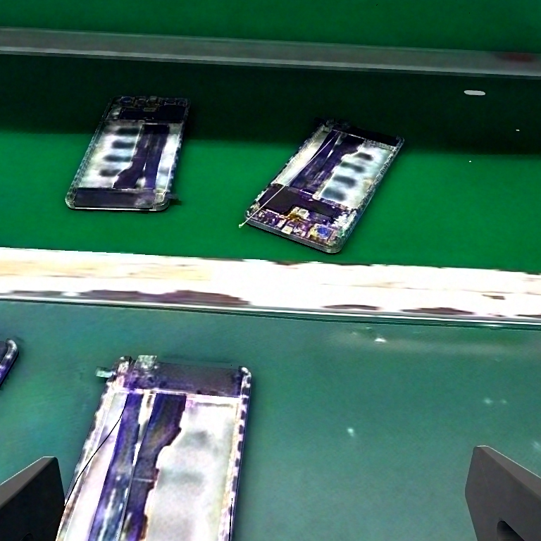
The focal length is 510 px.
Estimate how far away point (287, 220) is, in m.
0.36
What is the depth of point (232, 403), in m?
0.26
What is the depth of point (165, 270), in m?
0.33
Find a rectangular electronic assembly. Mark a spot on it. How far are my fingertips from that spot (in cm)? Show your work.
Where the fingertips would meet: at (266, 472), depth ~ 11.1 cm
Rectangular electronic assembly: at (129, 157), depth ~ 41.6 cm
Ahead = object depth - fingertip depth = 41.6 - 11.1 = 30.5 cm
Right of the fingertips ~ -11.5 cm
Down from the fingertips ~ -13.7 cm
Straight-line distance = sqrt(ahead**2 + right**2 + down**2) = sqrt(30.5**2 + (-11.5)**2 + (-13.7)**2) = 35.4 cm
